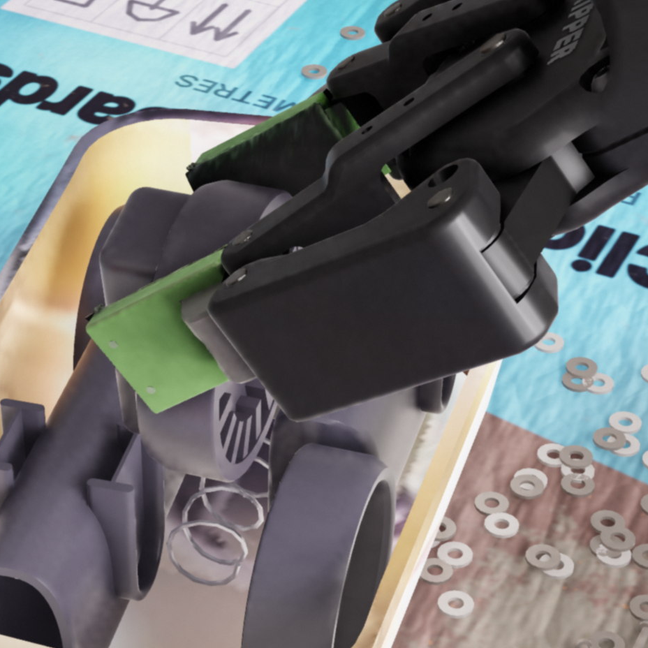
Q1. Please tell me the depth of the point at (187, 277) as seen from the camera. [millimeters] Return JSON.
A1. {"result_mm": 400}

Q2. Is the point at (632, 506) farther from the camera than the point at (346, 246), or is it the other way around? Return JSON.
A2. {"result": "point at (632, 506)"}

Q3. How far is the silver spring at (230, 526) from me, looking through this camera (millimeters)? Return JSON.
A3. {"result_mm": 566}

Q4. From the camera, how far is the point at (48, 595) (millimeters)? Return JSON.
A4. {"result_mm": 470}

